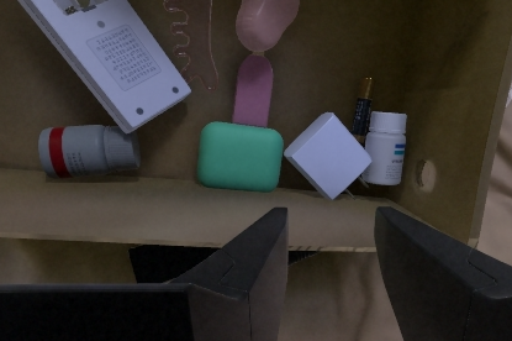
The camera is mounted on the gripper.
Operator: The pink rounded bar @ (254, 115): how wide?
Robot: About 2.3 cm across.
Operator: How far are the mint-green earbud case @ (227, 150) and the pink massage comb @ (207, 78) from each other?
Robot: Just about 4.6 cm.
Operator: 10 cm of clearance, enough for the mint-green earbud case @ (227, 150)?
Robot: Yes.
